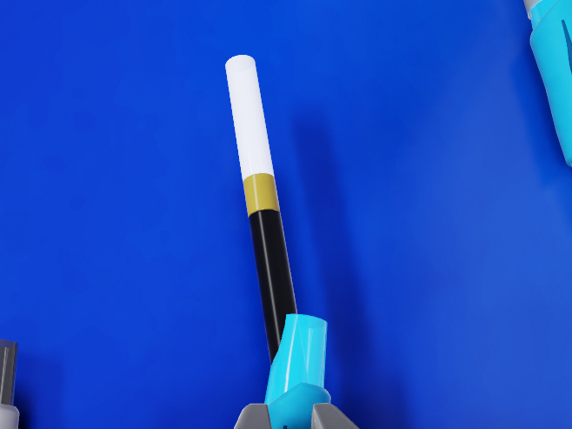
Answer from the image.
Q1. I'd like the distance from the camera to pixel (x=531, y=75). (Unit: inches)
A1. about 6.2 inches

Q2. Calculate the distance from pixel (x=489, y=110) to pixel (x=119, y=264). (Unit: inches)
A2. about 3.3 inches

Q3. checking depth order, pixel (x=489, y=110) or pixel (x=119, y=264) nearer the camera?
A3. pixel (x=119, y=264)

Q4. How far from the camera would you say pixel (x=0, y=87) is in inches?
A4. about 5.7 inches

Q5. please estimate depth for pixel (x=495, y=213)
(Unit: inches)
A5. about 5.7 inches

